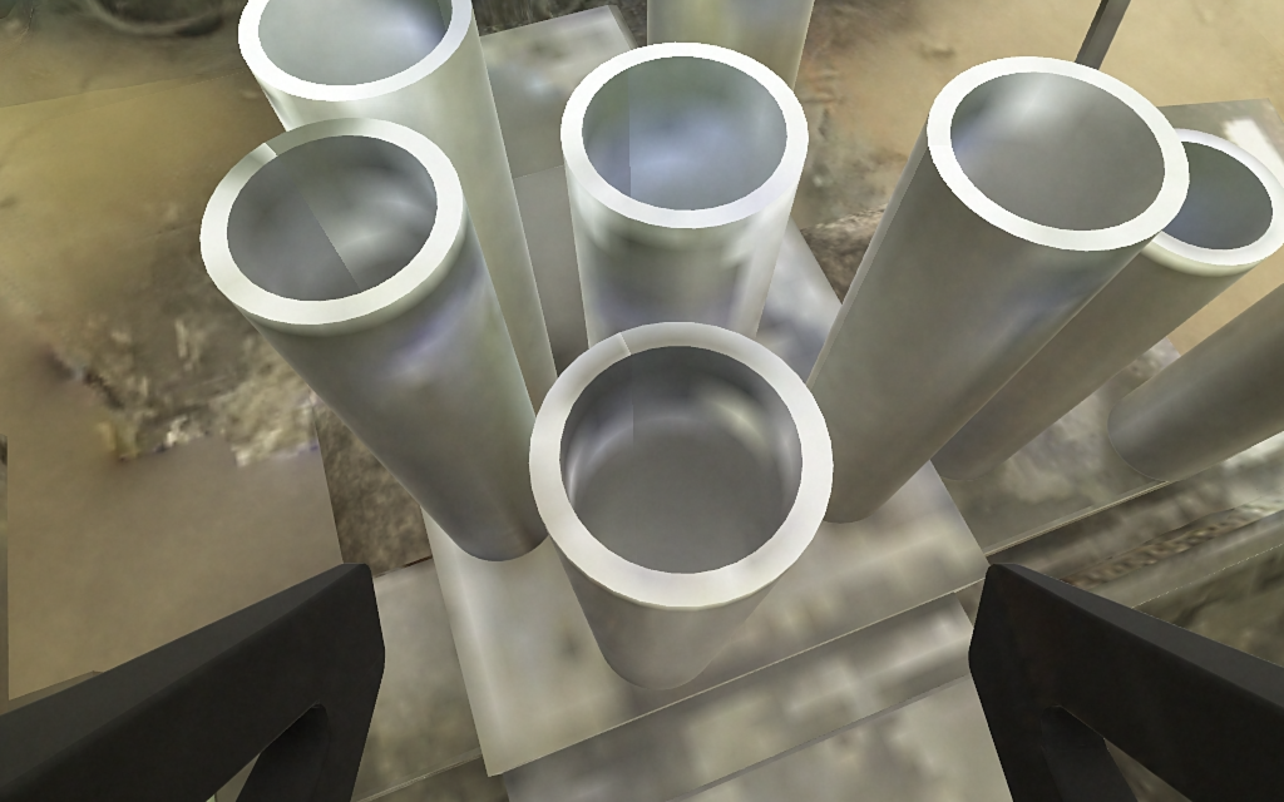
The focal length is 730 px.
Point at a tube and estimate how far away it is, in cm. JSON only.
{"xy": [697, 459], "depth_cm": 15.6}
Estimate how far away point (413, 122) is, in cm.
14.5
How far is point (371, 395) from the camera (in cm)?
13.9
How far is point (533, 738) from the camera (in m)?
0.24
